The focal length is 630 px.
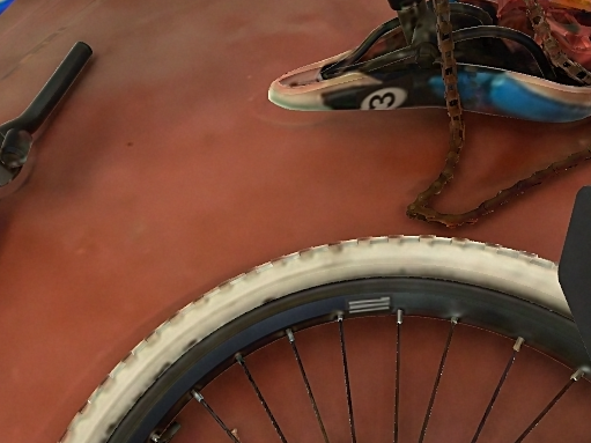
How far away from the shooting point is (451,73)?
1.390ft

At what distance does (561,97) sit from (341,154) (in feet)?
0.525

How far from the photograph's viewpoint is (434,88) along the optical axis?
448 mm

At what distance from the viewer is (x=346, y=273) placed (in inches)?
14.54

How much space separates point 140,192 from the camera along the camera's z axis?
1.734 ft

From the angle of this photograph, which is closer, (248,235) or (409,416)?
(409,416)

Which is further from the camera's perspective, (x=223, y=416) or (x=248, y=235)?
(x=248, y=235)

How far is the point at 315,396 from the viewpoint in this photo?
0.380 meters

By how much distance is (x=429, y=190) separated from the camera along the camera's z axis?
0.440 meters

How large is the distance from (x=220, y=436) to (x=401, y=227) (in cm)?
18.2

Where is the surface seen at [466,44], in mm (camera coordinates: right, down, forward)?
(133, -138, 493)

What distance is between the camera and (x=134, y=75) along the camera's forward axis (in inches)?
25.30

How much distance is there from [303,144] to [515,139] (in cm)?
16.0

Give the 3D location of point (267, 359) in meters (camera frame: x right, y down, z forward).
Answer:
(-0.018, 0.087, 0.402)

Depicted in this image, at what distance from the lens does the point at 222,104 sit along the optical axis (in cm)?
57.4

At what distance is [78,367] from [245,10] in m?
0.414

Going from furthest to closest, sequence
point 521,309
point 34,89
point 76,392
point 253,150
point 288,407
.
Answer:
point 34,89 → point 253,150 → point 76,392 → point 288,407 → point 521,309
